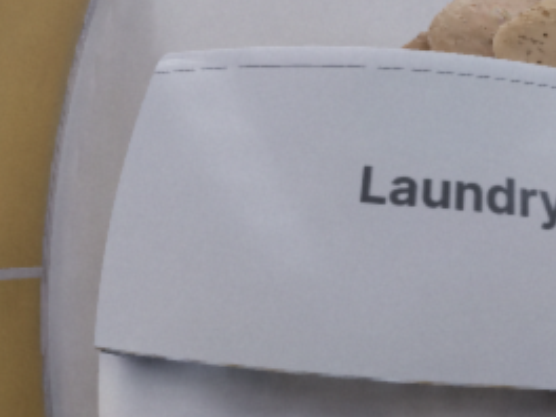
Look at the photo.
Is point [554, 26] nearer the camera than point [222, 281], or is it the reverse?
Point [222, 281]
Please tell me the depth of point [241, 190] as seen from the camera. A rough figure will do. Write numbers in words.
Five inches
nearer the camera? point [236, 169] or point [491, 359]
Point [491, 359]
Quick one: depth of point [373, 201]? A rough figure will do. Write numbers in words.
Five inches
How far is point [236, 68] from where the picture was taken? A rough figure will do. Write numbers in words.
Six inches
